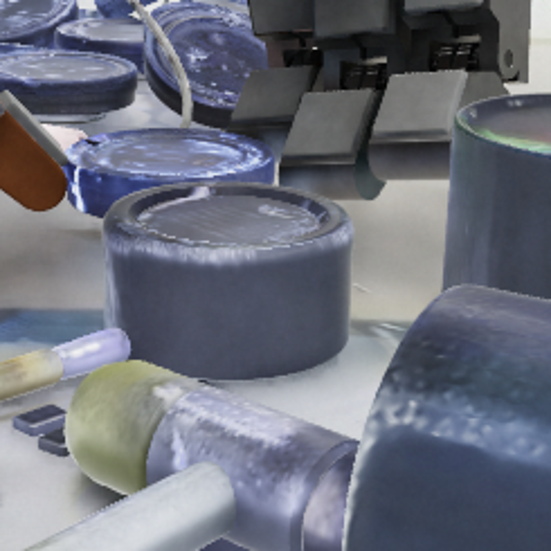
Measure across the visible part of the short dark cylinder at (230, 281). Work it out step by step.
Real size ≈ 6.2 cm
Opposite edges: (104, 281), (350, 281)
Size in the image = 350 - 104 = 246 px
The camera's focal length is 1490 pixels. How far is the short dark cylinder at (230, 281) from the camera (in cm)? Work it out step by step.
Depth = focal length · real size / size in the image = 1490 · 6.2 / 246 = 37.6 cm
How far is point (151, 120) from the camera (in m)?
0.620
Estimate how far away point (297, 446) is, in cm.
27.3
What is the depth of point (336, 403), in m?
0.357
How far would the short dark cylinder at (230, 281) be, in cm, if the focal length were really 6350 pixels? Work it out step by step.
Depth = focal length · real size / size in the image = 6350 · 6.2 / 246 = 160.0 cm
